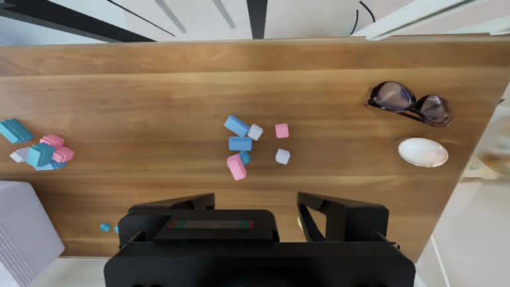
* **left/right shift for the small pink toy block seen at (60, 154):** left 36.3 centimeters
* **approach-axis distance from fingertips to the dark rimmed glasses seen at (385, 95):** 11.7 centimeters
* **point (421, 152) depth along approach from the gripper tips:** 11.0 centimeters
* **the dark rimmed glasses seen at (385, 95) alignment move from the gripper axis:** right 20.3 centimeters, then up 11.4 centimeters
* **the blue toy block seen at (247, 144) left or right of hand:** left
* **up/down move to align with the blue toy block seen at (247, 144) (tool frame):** up 3.5 centimeters
